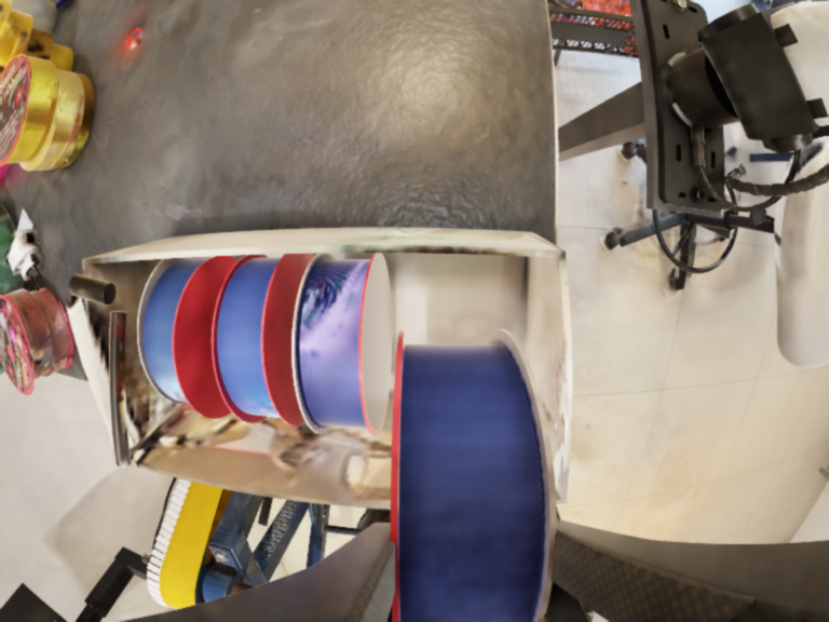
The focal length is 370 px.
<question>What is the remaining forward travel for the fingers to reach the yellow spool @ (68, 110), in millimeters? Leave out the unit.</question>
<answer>110</answer>
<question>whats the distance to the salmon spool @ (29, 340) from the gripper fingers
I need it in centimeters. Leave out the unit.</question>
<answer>40.5</answer>
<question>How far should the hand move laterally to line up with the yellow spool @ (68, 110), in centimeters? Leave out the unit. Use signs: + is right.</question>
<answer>-29.6</answer>
